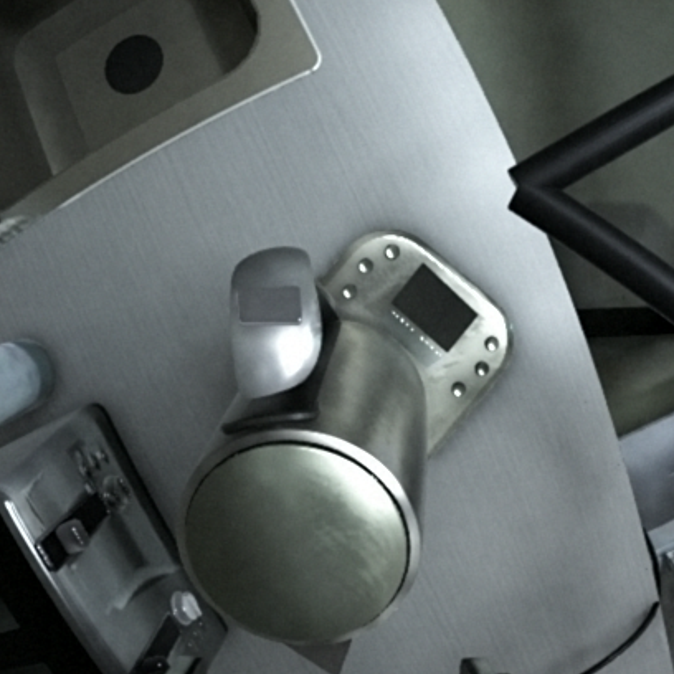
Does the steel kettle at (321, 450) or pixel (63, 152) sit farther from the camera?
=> Pixel (63, 152)
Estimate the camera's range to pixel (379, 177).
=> ~0.468 metres
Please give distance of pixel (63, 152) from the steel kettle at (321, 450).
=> ~0.609 metres
